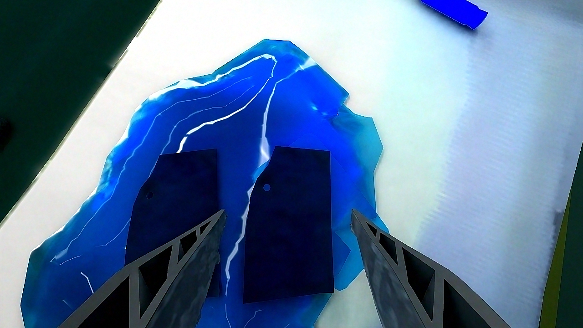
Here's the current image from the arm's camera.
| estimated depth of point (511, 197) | 14 cm |
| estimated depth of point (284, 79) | 15 cm |
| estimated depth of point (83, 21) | 19 cm |
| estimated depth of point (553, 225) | 13 cm |
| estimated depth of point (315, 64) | 16 cm |
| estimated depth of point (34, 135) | 17 cm |
